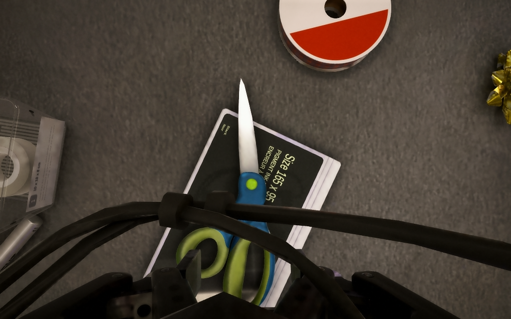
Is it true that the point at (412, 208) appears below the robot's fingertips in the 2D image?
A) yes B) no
B

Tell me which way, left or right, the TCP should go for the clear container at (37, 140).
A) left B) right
A

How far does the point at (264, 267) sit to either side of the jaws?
Right by 1.3 cm

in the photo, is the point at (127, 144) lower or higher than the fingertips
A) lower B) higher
B

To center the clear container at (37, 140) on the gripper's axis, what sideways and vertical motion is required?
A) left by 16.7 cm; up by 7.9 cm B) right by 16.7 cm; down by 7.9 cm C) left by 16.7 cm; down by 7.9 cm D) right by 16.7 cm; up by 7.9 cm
A

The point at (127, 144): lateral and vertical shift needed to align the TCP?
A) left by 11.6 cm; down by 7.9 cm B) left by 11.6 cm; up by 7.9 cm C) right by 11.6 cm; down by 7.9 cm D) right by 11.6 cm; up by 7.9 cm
B

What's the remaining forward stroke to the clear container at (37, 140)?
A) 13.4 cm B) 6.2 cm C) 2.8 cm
B

